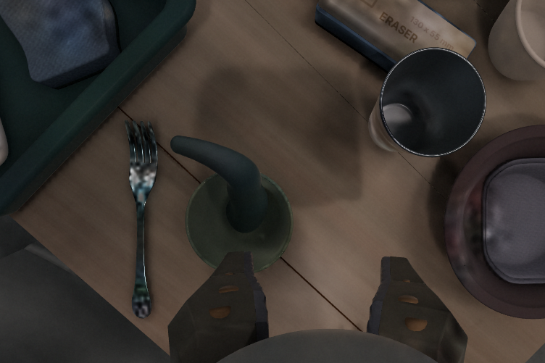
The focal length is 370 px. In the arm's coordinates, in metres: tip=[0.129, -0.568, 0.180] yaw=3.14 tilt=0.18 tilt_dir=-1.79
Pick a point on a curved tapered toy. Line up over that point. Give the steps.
Curved tapered toy: at (240, 185)
Spot straight below the gripper: (310, 235)
Gap right in the picture ≈ -0.046 m
Gap up in the picture ≈ 0.050 m
Picture right, in the arm's axes = (cos(yaw), sin(yaw)) = (cos(3.14), sin(3.14)) = (-1.000, 0.002)
Picture up, in the arm's axes = (-sin(yaw), cos(yaw)) = (-0.002, -1.000)
Move = gap right * picture right + gap up * picture up = -0.046 * (-1.000, 0.002) + 0.050 * (-0.002, -1.000) = (0.046, -0.050) m
New position = tip + move = (0.129, -0.568) + (0.046, -0.050) = (0.175, -0.618) m
Length of the move = sqrt(0.046^2 + (-0.050)^2) = 0.068 m
Lined up already (within 0.02 m)? 0.068 >= 0.02, so no
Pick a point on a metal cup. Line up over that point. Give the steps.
Metal cup: at (422, 111)
Spot straight below the gripper: (310, 235)
Gap right in the picture ≈ 0.100 m
Gap up in the picture ≈ 0.114 m
Picture right, in the arm's axes = (cos(yaw), sin(yaw)) = (cos(3.14), sin(3.14)) = (-1.000, 0.002)
Picture up, in the arm's axes = (-sin(yaw), cos(yaw)) = (-0.002, -1.000)
Move = gap right * picture right + gap up * picture up = 0.100 * (-1.000, 0.002) + 0.114 * (-0.002, -1.000) = (-0.100, -0.114) m
New position = tip + move = (0.129, -0.568) + (-0.100, -0.114) = (0.029, -0.682) m
Length of the move = sqrt((-0.100)^2 + (-0.114)^2) = 0.152 m
Lined up already (within 0.02 m)? 0.152 >= 0.02, so no
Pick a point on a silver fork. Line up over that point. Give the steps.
Silver fork: at (143, 305)
Spot straight below the gripper: (310, 235)
Gap right in the picture ≈ -0.158 m
Gap up in the picture ≈ -0.065 m
Picture right, in the arm's axes = (cos(yaw), sin(yaw)) = (cos(3.14), sin(3.14)) = (-1.000, 0.002)
Picture up, in the arm's axes = (-sin(yaw), cos(yaw)) = (-0.002, -1.000)
Move = gap right * picture right + gap up * picture up = -0.158 * (-1.000, 0.002) + (-0.065) * (-0.002, -1.000) = (0.158, 0.065) m
New position = tip + move = (0.129, -0.568) + (0.158, 0.065) = (0.287, -0.503) m
Length of the move = sqrt(0.158^2 + 0.065^2) = 0.171 m
Lined up already (within 0.02 m)? 0.171 >= 0.02, so no
